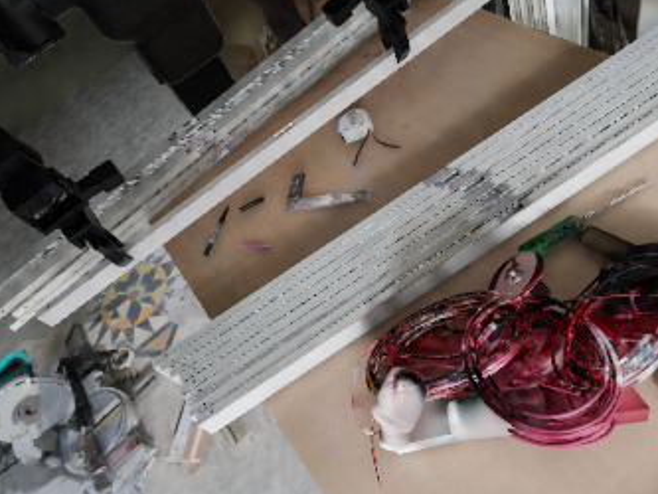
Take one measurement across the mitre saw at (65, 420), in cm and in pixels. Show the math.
Physical span ≈ 43.5 cm
Opposite edges: (56, 468), (76, 365)
Apparent span = sqrt((76 - 56)^2 + (468 - 365)^2) = 105 px
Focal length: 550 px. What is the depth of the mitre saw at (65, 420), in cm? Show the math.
Distance = focal length * physical span / apparent span = 550 * 43.5 / 105 = 227.9 cm
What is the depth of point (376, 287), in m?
0.952
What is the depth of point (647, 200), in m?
0.911
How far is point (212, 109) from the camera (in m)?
1.380
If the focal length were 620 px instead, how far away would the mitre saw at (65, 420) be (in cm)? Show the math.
Distance = focal length * physical span / apparent span = 620 * 43.5 / 105 = 256.9 cm
